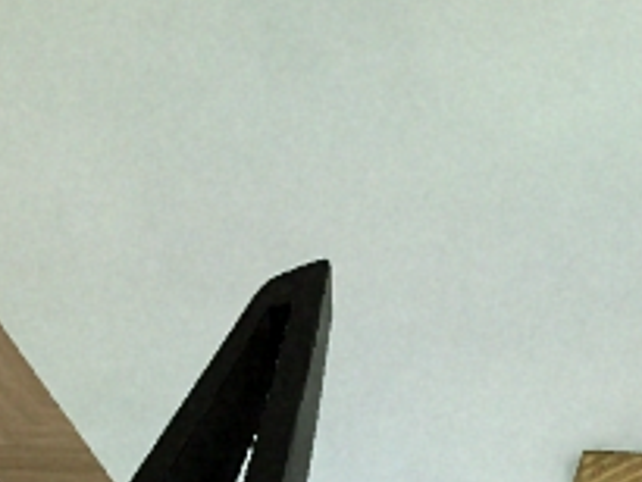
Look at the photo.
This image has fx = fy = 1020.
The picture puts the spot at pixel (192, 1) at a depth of 19.1 cm.
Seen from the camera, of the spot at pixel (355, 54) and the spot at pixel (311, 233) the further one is the spot at pixel (311, 233).
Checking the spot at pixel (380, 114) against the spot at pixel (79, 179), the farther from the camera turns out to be the spot at pixel (79, 179).
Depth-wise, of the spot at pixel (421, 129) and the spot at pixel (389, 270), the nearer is the spot at pixel (421, 129).
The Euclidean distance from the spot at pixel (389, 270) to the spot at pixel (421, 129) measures 5.6 cm.
